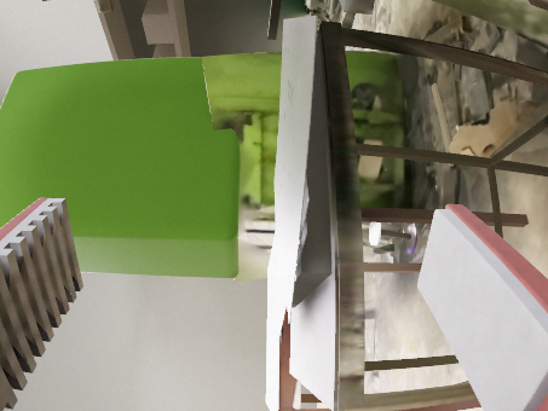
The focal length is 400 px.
The distance from the camera to the brown cardboard scrap at pixel 503,120 is 90.9 centimetres.
The distance from the camera to the spot at pixel 457,30 is 111.6 centimetres.
For the spot at pixel 317,74 versus the grey metal plate at pixel 303,29, closer to the camera is the grey metal plate at pixel 303,29.
The Euclidean distance from the brown cardboard scrap at pixel 503,120 to the spot at pixel 482,155 measures 14.2 centimetres.
